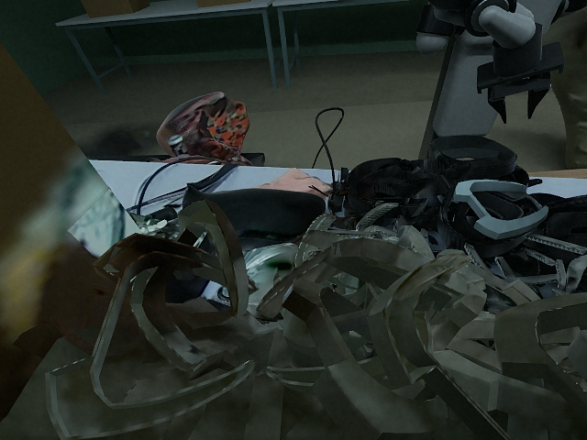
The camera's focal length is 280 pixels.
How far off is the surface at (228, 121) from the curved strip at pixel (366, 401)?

I get 109 cm.

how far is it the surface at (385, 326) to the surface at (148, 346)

Looks like 19 cm.

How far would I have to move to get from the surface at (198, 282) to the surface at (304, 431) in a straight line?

Just about 36 cm.

